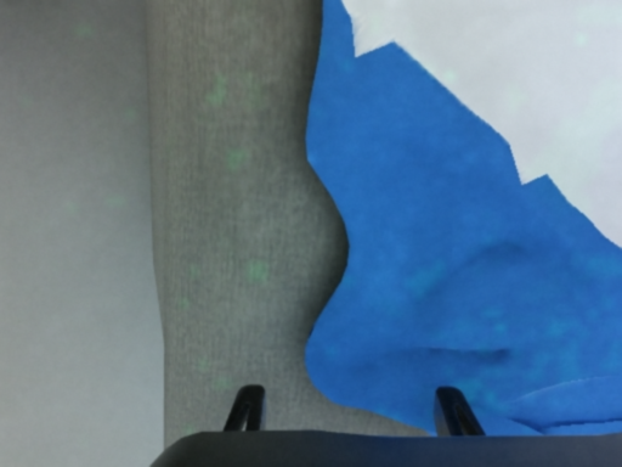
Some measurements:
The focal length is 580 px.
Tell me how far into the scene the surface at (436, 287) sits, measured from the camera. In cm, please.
14.2 cm.

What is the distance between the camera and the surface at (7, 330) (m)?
0.487 m.

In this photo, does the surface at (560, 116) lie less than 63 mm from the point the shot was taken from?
No.

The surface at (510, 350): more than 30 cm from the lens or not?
No.

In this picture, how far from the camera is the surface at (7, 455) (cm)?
54.9 cm.

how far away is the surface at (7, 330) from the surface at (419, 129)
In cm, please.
47.5 cm.

